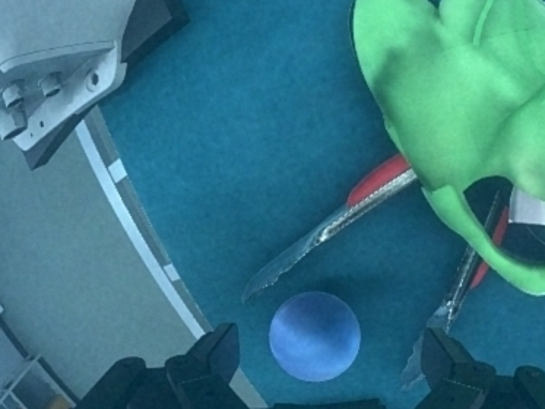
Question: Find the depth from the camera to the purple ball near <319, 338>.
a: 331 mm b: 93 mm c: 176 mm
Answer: c

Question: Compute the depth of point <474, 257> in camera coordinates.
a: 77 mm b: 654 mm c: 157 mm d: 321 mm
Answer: c

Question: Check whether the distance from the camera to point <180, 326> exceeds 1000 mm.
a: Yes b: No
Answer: a

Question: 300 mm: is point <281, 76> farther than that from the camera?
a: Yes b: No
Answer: b

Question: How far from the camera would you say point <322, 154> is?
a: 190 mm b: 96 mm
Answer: a

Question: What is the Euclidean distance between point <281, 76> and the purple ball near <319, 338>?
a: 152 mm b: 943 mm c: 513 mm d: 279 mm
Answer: a

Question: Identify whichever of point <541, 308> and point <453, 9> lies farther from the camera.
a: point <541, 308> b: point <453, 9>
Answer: a

